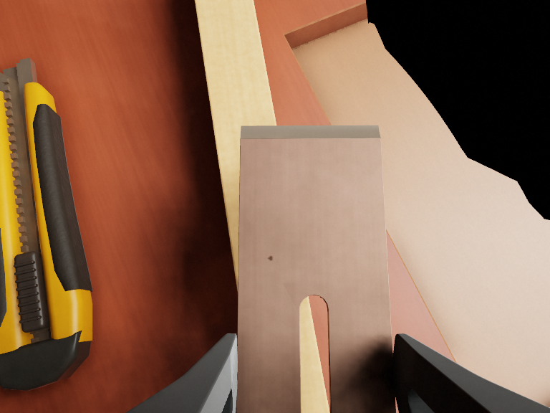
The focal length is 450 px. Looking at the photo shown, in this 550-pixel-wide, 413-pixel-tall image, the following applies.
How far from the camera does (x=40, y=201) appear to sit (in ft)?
0.662

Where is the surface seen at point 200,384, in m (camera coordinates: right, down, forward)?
(-0.014, 0.033, 0.083)

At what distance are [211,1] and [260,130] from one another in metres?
0.100

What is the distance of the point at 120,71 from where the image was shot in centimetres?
24.0

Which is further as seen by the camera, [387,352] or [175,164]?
[175,164]

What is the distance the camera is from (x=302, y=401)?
16.3 centimetres

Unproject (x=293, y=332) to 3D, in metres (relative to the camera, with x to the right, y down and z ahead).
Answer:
(0.005, 0.035, 0.125)

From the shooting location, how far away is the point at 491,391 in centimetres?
8.0

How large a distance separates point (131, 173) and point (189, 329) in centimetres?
8.3

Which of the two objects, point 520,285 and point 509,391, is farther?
point 520,285

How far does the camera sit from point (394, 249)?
216 mm

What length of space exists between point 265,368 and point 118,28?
206 millimetres

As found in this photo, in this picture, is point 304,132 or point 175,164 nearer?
point 304,132

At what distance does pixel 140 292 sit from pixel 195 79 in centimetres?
11.4

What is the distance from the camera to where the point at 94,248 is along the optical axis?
0.216 meters

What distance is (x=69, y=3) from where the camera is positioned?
0.250 metres

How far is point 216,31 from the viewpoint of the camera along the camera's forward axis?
202 mm
